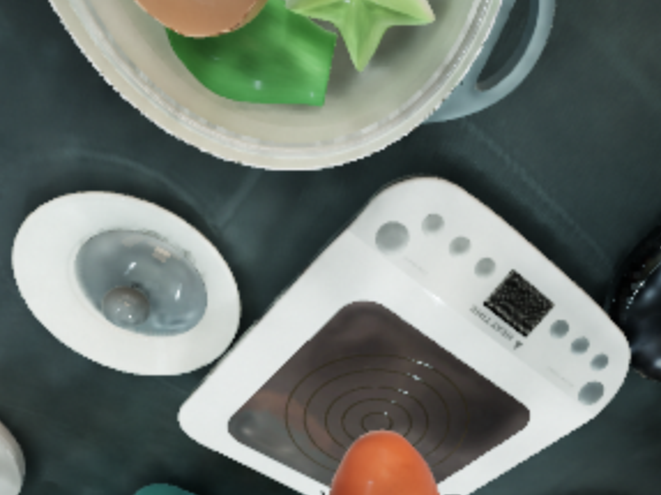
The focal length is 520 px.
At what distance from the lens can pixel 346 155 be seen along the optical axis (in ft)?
0.523

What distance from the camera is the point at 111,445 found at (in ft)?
1.049

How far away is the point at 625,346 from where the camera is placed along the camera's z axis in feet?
0.725

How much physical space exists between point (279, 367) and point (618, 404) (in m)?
0.189

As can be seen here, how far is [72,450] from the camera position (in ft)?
1.066

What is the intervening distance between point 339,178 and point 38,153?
0.401 ft

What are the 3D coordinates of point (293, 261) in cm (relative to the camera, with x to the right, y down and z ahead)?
(-1.6, 0.8, 24.3)

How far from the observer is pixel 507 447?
9.68 inches

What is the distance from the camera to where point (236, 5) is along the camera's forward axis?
171 mm

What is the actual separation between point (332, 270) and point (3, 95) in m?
0.141

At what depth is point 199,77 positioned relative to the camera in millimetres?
178

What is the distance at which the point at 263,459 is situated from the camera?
26.5cm

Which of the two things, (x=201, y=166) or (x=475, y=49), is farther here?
(x=201, y=166)

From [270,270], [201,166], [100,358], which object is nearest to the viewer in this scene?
[201,166]

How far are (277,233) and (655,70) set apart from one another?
6.29 inches

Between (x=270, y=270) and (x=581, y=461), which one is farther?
(x=581, y=461)

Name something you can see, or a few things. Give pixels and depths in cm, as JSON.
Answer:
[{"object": "white toy induction cooker", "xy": [480, 344], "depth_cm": 21.5}]

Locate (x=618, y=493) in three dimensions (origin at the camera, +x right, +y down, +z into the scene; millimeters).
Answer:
(188, 160, 306)
